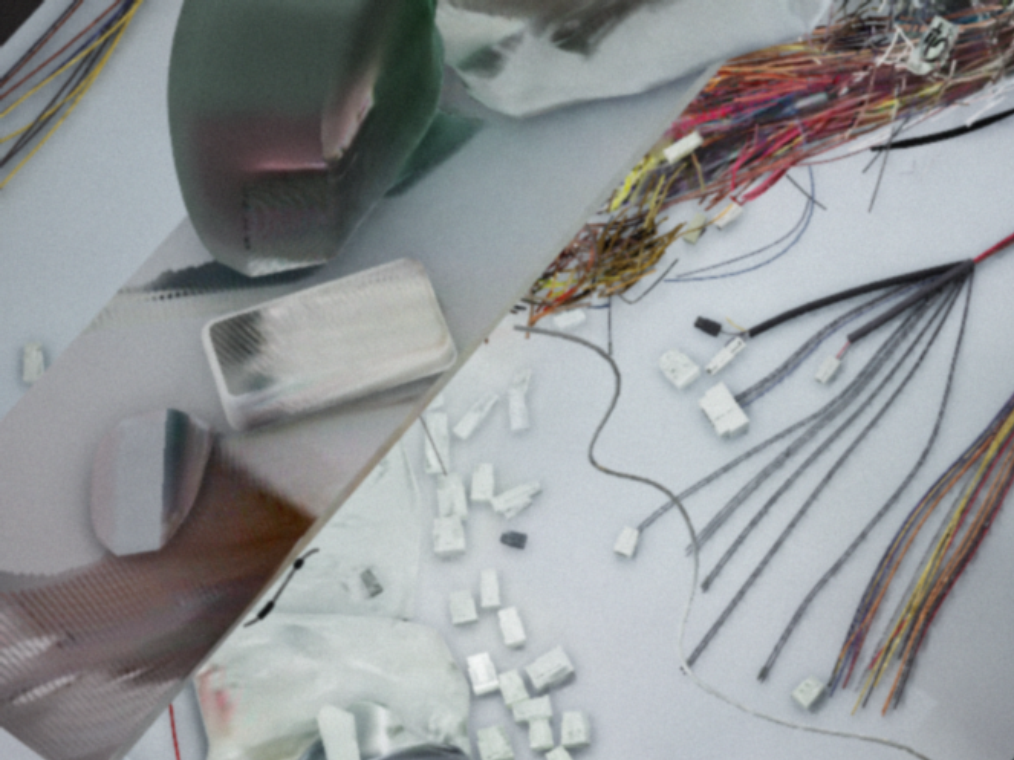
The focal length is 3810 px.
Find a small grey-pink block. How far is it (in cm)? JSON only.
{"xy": [167, 461], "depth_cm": 213.4}
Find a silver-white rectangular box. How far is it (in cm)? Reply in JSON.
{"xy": [309, 358], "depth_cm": 214.8}
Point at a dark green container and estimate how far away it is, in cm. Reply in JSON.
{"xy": [308, 139], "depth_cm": 210.0}
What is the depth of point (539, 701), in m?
2.48
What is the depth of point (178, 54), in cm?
208.6
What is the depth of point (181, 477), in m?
2.14
